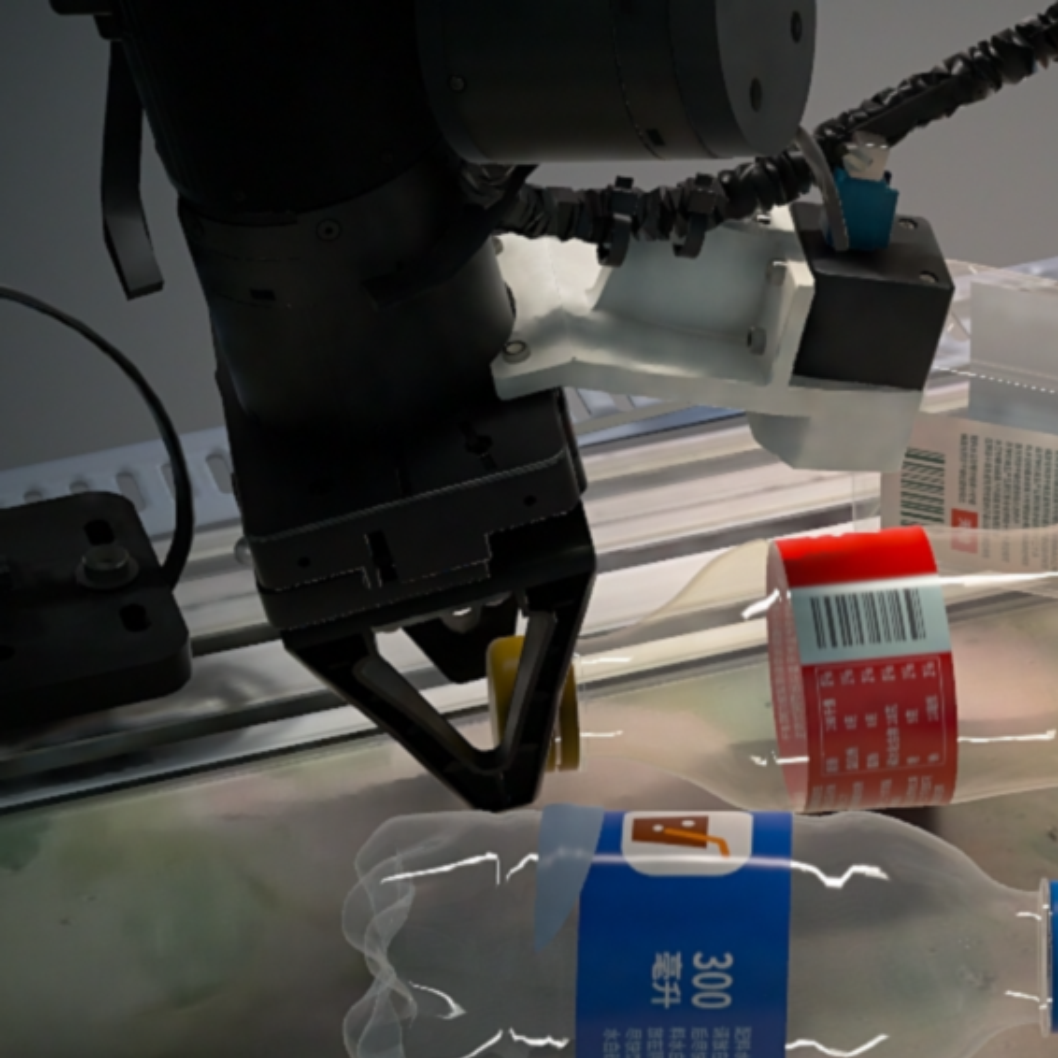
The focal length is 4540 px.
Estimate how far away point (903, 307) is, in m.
0.911
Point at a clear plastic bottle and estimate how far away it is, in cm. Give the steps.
Location: (845, 643)
Endpoints: (894, 527), (915, 805)
Size in the image = √((915 - 894)² + (805 - 527)²) = 279 px
Real size ≈ 6.0 cm
Distance from the camera = focal length × real size / size in the image = 4540 × 6.0 / 279 = 97.6 cm
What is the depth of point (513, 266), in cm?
91.9
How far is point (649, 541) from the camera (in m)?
1.072
